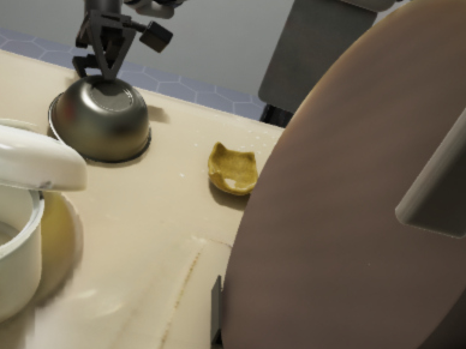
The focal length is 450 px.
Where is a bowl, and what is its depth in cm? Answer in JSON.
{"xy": [81, 122], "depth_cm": 59.2}
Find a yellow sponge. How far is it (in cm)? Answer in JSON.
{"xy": [219, 162], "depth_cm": 65.9}
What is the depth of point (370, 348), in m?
0.23
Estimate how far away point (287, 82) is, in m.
1.04
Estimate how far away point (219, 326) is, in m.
0.40
